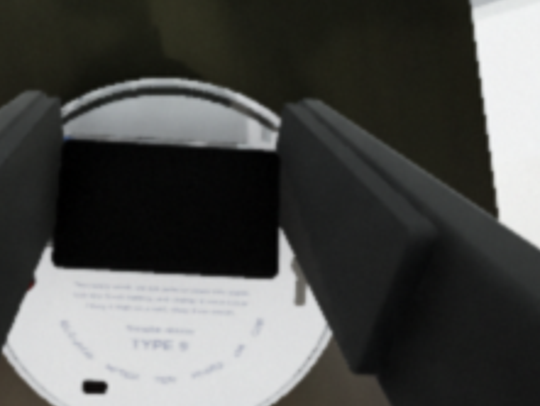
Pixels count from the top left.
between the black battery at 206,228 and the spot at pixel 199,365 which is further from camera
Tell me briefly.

The spot at pixel 199,365, by depth.

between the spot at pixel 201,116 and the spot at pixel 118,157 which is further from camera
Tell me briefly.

The spot at pixel 201,116, by depth.

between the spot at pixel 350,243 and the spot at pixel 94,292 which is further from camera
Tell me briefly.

The spot at pixel 94,292, by depth.

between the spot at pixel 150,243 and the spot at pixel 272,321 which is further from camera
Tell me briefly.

The spot at pixel 272,321, by depth.

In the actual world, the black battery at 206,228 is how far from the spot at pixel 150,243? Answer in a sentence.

The distance is about 11 mm.

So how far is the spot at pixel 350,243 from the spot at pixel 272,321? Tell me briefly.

63 mm or so.

